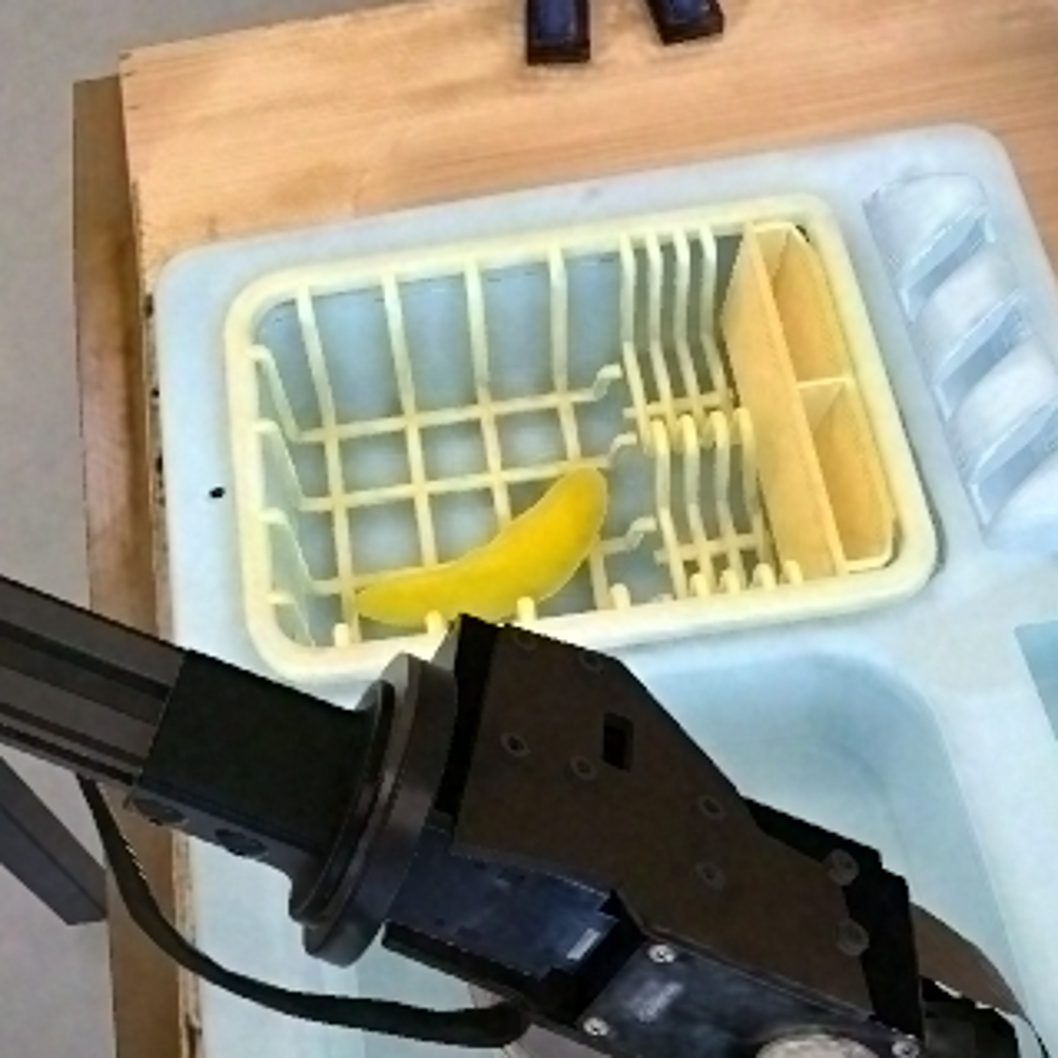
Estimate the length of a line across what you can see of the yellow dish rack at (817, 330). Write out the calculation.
Real span ≈ 18.1 cm
Edges: (232, 487), (891, 392)
Apparent span = √((891 - 232)² + (487 - 392)²) = 666 px
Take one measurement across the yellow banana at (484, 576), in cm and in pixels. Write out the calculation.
Real span ≈ 6.8 cm
Edges: (404, 623), (606, 506)
Apparent span = √((606 - 404)² + (623 - 506)²) = 233 px
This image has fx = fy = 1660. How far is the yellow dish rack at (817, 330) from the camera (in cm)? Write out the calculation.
Distance from the camera = focal length · real span / apparent span = 1660 · 18.1 / 666 = 45.1 cm
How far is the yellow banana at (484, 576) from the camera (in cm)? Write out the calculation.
Distance from the camera = focal length · real span / apparent span = 1660 · 6.8 / 233 = 48.4 cm
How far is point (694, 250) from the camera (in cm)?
49.7
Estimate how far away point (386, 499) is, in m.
0.512
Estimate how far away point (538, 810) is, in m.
0.250
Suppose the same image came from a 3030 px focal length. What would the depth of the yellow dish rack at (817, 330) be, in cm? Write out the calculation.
Distance from the camera = focal length · real span / apparent span = 3030 · 18.1 / 666 = 82.3 cm
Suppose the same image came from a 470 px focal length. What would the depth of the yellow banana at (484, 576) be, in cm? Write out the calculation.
Distance from the camera = focal length · real span / apparent span = 470 · 6.8 / 233 = 13.7 cm
